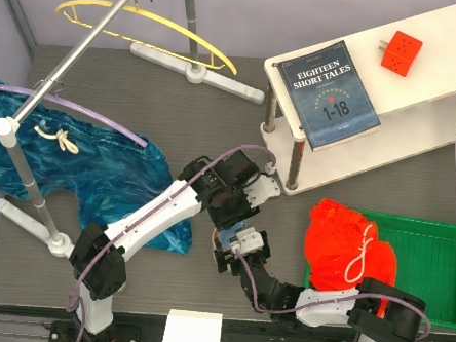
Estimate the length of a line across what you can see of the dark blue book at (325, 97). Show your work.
Real size ≈ 15.0 cm
Opposite edges: (295, 110), (362, 82)
Apparent size = √((362 - 295)² + (110 - 82)²) = 73 px
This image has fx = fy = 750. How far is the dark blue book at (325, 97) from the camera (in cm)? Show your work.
Depth = focal length · real size / apparent size = 750 · 15.0 / 73 = 154.1 cm
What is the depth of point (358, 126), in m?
1.496
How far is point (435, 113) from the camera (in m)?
1.860
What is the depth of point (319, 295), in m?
1.418
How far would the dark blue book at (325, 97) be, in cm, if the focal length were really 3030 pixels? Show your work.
Depth = focal length · real size / apparent size = 3030 · 15.0 / 73 = 622.6 cm
